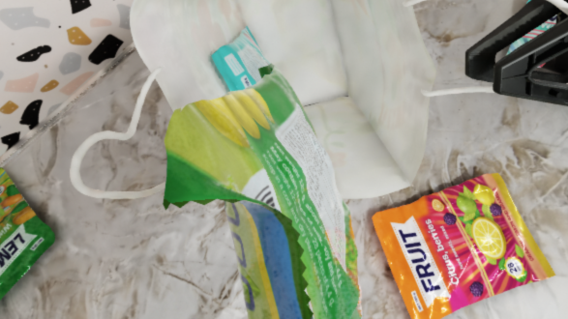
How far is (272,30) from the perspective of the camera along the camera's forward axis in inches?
18.91

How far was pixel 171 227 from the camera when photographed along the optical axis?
1.669 feet

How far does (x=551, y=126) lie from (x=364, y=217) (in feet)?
0.881

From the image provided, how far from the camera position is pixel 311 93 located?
0.517m

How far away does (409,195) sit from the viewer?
0.461m

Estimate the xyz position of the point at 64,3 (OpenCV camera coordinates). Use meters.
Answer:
(-0.305, -0.221, 0.530)

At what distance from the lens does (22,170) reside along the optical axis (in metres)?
0.580

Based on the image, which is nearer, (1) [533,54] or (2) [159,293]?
(1) [533,54]

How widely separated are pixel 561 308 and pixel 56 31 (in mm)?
738

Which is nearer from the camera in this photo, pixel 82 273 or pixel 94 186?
pixel 82 273

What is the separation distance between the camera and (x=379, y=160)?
32.6 centimetres

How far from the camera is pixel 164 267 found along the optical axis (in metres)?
0.495

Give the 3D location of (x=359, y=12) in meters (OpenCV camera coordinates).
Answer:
(0.084, -0.162, 0.392)

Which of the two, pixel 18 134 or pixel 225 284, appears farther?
pixel 18 134

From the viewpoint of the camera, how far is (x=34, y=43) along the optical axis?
0.540 m

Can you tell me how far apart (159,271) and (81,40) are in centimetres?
37.2

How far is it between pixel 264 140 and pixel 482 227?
0.408 m
